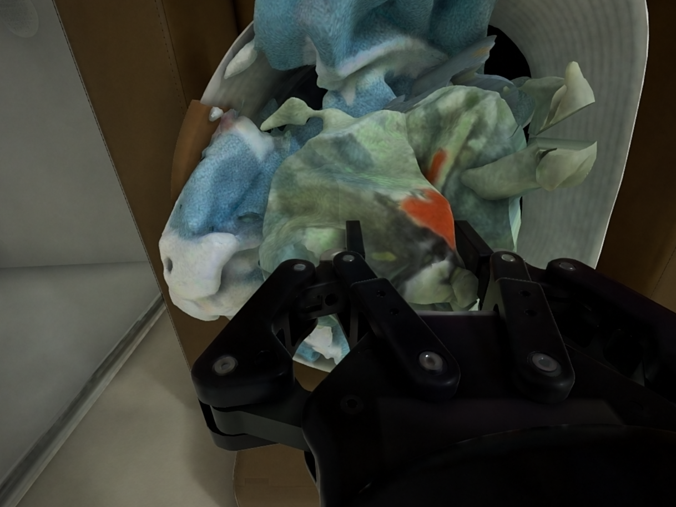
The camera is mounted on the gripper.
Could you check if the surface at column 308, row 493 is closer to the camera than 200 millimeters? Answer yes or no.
no

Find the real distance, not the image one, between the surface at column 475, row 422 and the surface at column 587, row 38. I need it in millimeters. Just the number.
304

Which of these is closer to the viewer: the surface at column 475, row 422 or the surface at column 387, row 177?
surface at column 475, row 422

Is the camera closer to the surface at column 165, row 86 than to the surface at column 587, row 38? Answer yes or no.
no

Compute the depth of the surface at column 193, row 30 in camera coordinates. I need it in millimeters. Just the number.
343

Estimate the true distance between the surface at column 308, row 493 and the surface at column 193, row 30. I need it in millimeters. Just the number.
554

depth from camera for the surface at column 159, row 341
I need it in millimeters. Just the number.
816

